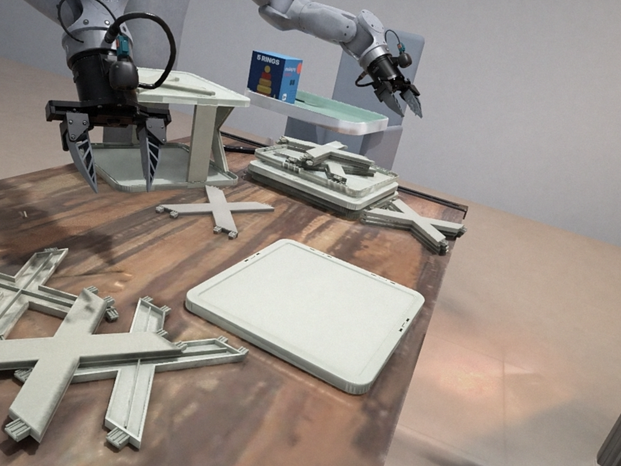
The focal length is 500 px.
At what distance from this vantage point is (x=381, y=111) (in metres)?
1.931

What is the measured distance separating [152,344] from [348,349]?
0.214 meters

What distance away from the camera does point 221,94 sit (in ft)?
3.168

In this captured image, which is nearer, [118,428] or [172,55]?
[118,428]

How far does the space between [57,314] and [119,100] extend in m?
0.250

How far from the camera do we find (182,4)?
3.656 ft

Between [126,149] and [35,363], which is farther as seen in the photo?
[126,149]

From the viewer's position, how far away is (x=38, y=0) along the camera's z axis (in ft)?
1.966

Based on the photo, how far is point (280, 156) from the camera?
1120mm

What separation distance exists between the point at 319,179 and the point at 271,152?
0.564ft

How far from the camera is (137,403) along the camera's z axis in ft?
1.456

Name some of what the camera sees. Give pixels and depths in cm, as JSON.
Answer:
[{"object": "pale panel", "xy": [278, 316], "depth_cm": 60.0}]

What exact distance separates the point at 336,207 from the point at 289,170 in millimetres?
140

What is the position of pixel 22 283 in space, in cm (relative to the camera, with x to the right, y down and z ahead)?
(-32.6, 5.7, 56.7)

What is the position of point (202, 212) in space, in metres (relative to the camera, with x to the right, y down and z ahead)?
(-0.182, -0.034, 0.849)

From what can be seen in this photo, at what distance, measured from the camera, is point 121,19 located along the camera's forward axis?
551mm

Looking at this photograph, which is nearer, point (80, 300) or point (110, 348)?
point (110, 348)

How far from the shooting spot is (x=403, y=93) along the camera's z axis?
1.259 metres
